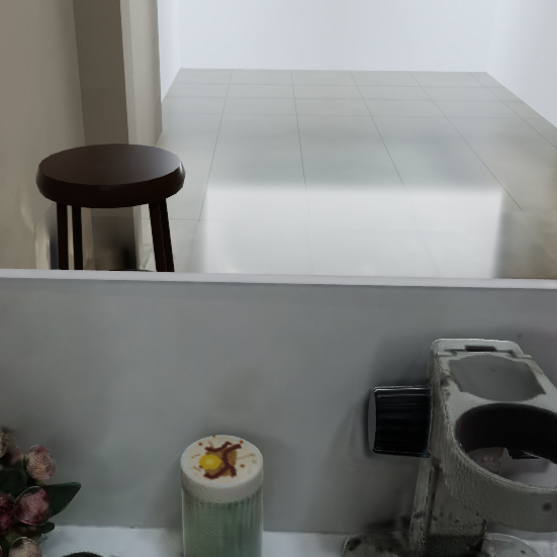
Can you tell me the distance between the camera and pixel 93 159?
1.62m

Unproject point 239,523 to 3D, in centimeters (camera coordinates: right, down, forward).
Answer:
(-3.0, 18.9, 58.7)

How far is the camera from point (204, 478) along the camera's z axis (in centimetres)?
57.4

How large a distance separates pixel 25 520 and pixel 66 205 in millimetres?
1066

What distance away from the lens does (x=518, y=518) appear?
16.73 inches

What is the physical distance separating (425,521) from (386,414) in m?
0.12

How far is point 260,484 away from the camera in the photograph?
1.946ft

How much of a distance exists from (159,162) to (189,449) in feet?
3.59

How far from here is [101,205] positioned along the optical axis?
1.49 metres

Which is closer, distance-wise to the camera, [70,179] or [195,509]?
[195,509]

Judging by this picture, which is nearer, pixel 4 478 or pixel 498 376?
pixel 498 376

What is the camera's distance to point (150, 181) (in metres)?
1.52

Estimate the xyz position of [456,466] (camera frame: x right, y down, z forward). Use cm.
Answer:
(10.2, 10.9, 44.6)

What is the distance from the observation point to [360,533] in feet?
2.18

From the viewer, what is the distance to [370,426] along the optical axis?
1.897 ft

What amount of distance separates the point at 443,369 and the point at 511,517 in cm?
12.6
